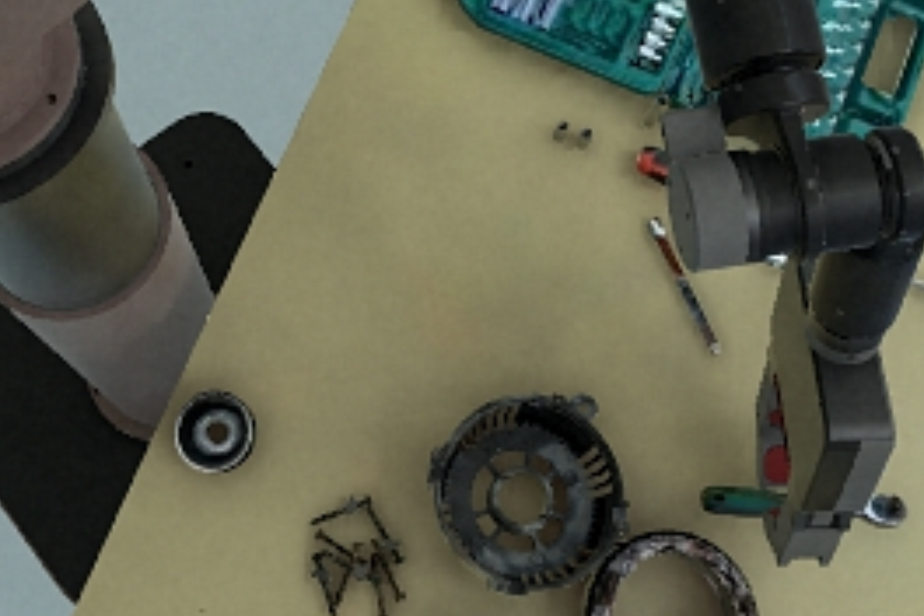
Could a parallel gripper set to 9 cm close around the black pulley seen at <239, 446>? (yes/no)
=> yes
